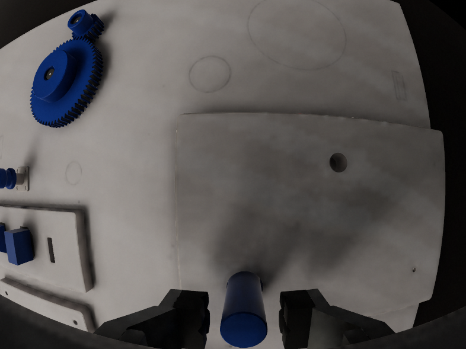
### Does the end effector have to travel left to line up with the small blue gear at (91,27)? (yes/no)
yes

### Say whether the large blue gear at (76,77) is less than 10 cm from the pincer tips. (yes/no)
no

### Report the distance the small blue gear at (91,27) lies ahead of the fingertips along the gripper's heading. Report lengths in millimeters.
roughly 20 mm

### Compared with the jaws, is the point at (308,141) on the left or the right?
right

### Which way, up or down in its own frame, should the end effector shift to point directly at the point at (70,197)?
up

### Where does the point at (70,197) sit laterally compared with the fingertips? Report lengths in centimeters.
10.7 cm to the left

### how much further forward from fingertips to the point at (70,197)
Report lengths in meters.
roughly 0.031 m

